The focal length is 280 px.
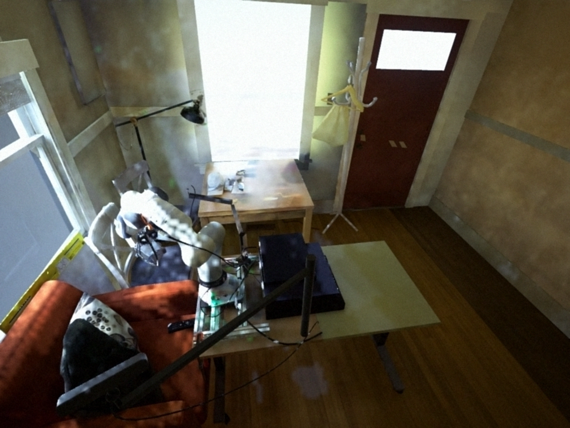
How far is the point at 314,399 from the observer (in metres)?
1.78

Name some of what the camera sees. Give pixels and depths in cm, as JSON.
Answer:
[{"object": "black remote control", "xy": [184, 323], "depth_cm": 163.8}, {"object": "white chair", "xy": [137, 171], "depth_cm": 238.0}]

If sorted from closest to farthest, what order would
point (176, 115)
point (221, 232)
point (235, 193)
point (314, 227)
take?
1. point (221, 232)
2. point (235, 193)
3. point (176, 115)
4. point (314, 227)

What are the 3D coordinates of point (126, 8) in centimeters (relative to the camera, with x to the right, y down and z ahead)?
(-117.5, -152.6, 207.0)

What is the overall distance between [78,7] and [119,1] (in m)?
0.28

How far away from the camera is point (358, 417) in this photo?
170.5 cm

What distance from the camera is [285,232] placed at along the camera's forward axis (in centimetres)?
314.9

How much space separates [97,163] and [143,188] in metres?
0.75

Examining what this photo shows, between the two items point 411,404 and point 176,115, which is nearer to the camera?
point 411,404

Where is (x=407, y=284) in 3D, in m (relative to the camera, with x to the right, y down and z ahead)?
(0.687, 0.394, 1.562)

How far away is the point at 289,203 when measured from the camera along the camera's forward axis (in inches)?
88.91

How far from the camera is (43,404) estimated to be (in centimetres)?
110.7

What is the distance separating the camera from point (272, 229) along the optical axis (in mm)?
3171

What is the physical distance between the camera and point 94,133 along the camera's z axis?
2104mm

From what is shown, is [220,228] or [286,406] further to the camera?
[286,406]

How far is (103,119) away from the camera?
2265 millimetres

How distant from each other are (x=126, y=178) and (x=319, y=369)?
2.07m

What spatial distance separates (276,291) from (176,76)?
2211mm
